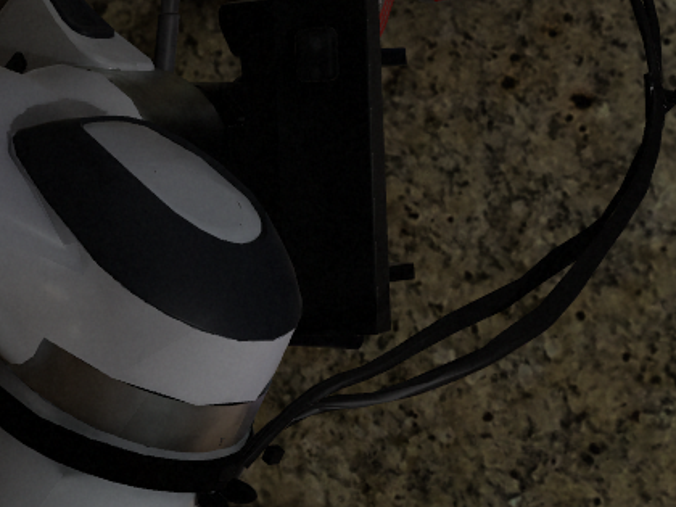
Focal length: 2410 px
The spot at (x=620, y=195) farther than the spot at (x=234, y=210) by, in centimeters? A rough figure will do.
=> about 12 cm
Depth to the spot at (x=506, y=359), please. (Unit: centimeters) A rough figure will do.
=> about 131 cm
farther from camera: the spot at (x=94, y=267) or the spot at (x=441, y=156)?
=> the spot at (x=441, y=156)
How much distance separates the camera from the spot at (x=76, y=12), in centimeters? A rough figure will do.
=> about 92 cm
From where this photo was taken, how far away is the spot at (x=234, y=498), in centimeters? A rough figure will do.
=> about 81 cm
